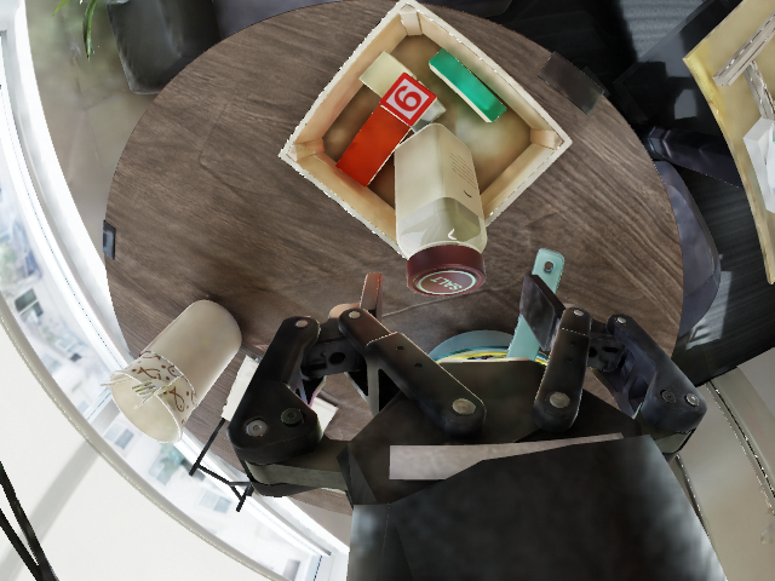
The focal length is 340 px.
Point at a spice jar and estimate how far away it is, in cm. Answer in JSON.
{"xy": [447, 190], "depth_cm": 17.5}
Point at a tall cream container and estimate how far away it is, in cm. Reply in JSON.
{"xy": [205, 327], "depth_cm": 31.0}
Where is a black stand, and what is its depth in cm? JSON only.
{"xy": [234, 489], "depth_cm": 39.4}
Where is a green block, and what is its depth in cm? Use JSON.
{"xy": [449, 64], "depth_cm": 18.1}
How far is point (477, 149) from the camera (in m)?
0.232
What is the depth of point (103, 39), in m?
0.579
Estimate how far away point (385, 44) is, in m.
0.182
